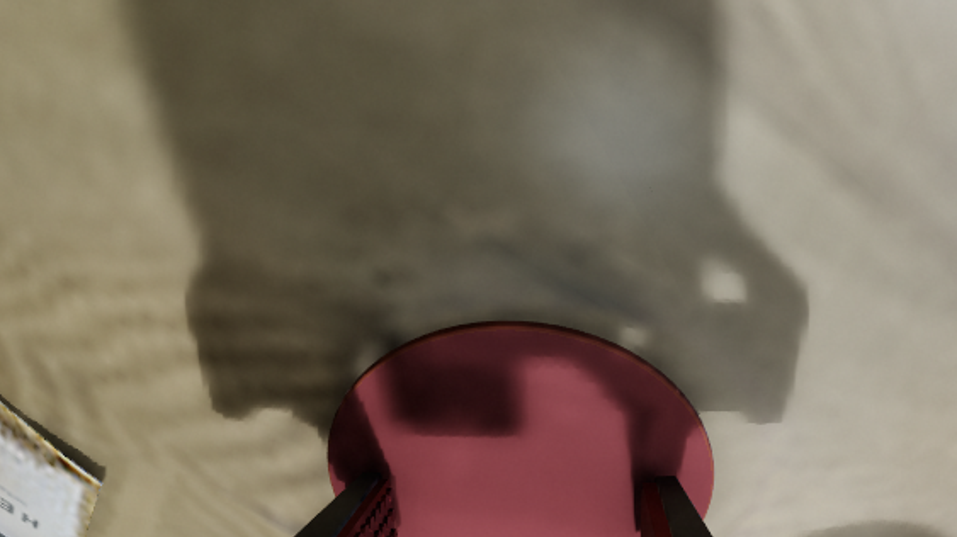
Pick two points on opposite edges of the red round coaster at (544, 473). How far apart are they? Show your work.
Real size ~ 8.7 cm
Edges: (328, 464), (713, 464)
Apparent size = 713 - 328 = 385 px
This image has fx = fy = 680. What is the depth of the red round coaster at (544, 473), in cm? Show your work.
Distance from the camera = focal length * real size / apparent size = 680 * 8.7 / 385 = 15.4 cm
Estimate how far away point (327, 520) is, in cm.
11.9
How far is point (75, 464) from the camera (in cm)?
14.7
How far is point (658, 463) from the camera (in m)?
0.144
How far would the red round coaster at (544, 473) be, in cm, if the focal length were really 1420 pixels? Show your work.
Distance from the camera = focal length * real size / apparent size = 1420 * 8.7 / 385 = 32.1 cm
